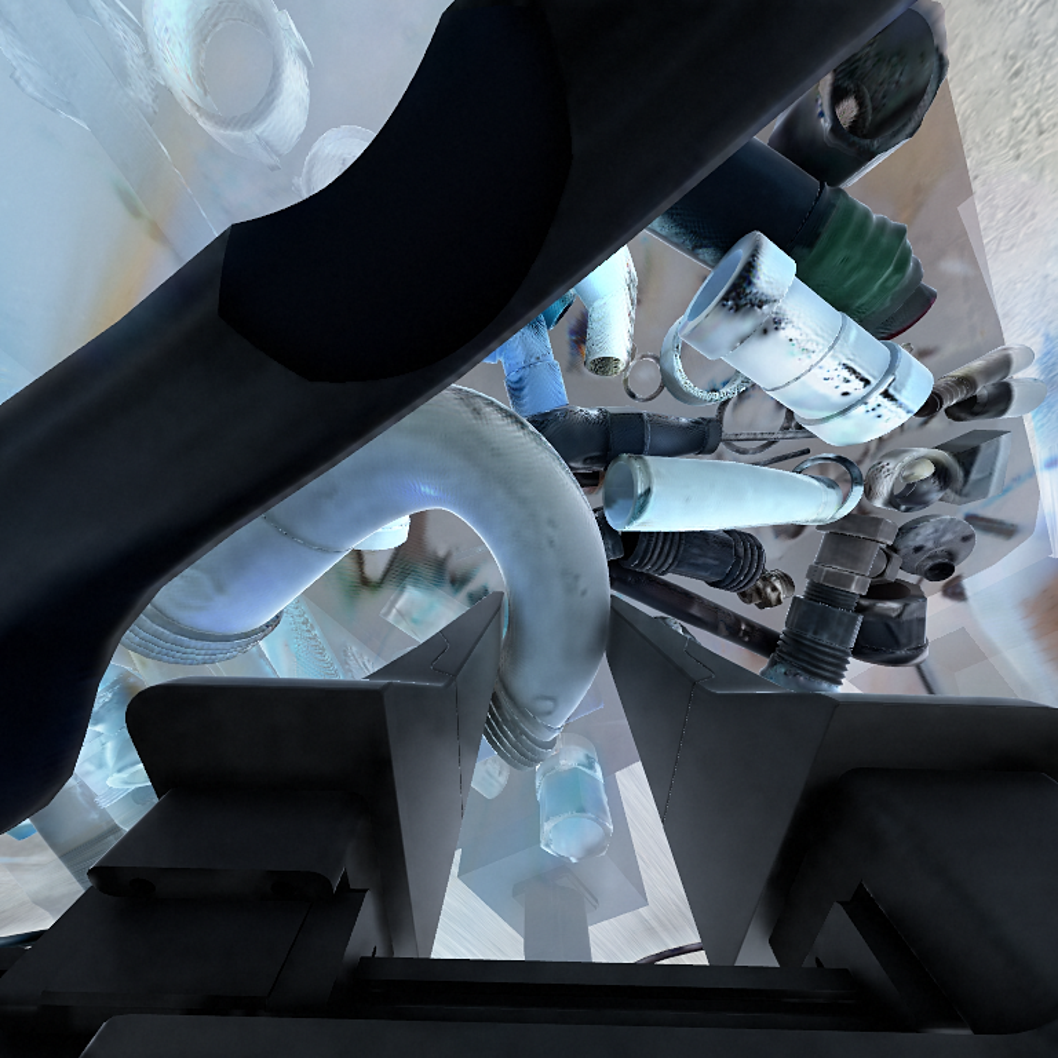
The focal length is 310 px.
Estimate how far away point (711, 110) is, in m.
0.01
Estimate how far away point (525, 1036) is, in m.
0.02
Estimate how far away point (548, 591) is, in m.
0.08
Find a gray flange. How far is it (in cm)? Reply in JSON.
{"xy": [938, 551], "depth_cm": 17.7}
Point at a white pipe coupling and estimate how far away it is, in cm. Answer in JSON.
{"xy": [747, 316], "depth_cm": 11.8}
